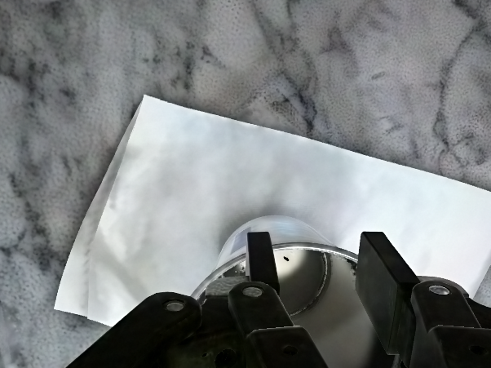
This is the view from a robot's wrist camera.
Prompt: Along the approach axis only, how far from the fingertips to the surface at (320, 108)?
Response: 14.8 centimeters.

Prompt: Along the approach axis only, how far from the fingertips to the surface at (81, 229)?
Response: 13.0 centimeters.

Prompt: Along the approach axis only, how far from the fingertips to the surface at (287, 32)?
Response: 15.5 centimeters.

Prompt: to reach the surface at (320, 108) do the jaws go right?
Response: Yes.

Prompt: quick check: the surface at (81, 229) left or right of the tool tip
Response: Left.

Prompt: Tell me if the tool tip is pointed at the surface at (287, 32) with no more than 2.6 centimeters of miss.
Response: No.

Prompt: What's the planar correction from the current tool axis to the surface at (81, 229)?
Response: 11.0 centimeters left and 4.2 centimeters down.

